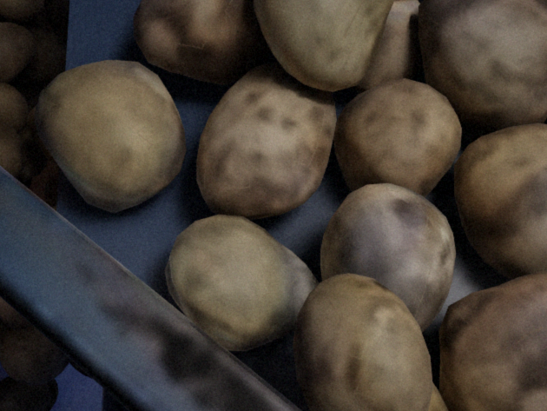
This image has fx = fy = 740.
Looking at this photo, what's the depth of the loose potato near (402, 130) in cm?
23.2

Tell me how far into the scene the spot at pixel (320, 86) sits, measured from the camera. [cm]
23.5

What's the as-the-crow-flies distance from the loose potato near (402, 130) to the spot at pixel (546, 21) in cm?
5.7

I need the actual distance from the spot at pixel (372, 58) to the spot at pixel (504, 195), not the on-screen one. [cm]
5.9

Between the spot at pixel (335, 354) and the spot at pixel (504, 195), what's closest to the camera?
spot at pixel (335, 354)

